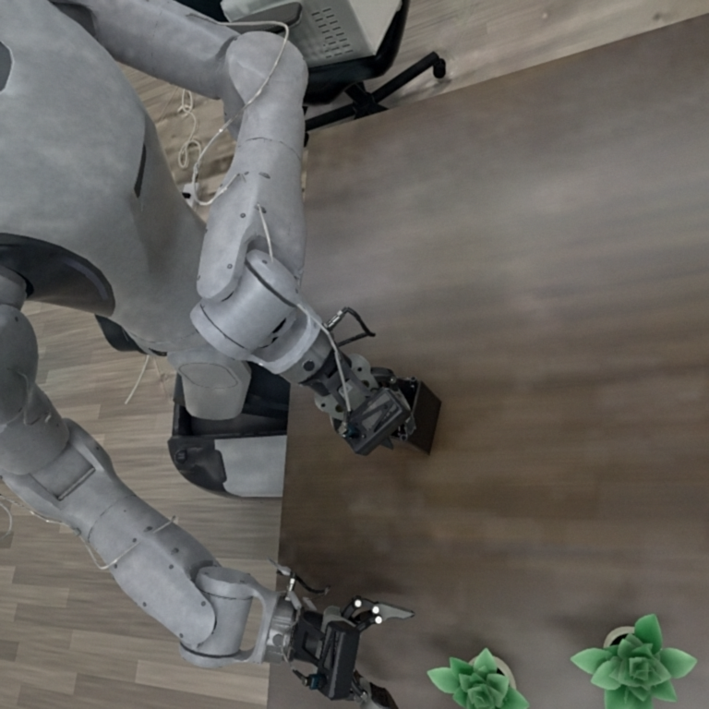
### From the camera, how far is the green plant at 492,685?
576 mm

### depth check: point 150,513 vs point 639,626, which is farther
point 150,513

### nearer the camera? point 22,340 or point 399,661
point 22,340

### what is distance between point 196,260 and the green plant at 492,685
672 mm

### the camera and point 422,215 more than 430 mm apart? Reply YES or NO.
YES

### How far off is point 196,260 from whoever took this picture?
728 mm

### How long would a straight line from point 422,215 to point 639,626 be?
683 mm

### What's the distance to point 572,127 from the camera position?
840 mm

